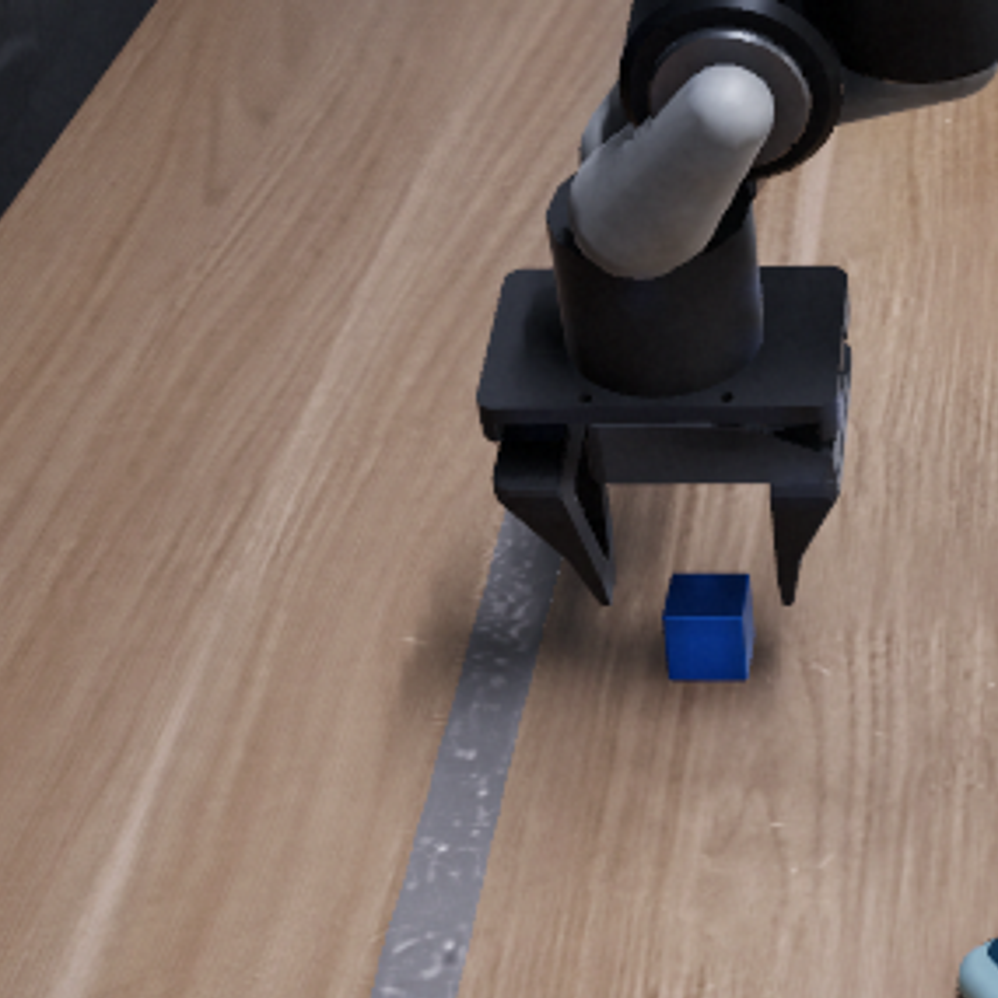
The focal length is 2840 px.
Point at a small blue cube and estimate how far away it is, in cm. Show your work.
Position in the image: (712, 653)
Edge pixels: (709, 574), (709, 682)
Size in pixels = 682 - 574 = 108 px
Actual size ≈ 3.4 cm
Depth = focal length * actual size / size in pixels = 2840 * 3.4 / 108 = 89.4 cm
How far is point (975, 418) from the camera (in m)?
1.027
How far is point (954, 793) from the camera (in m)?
0.846
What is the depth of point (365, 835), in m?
0.838
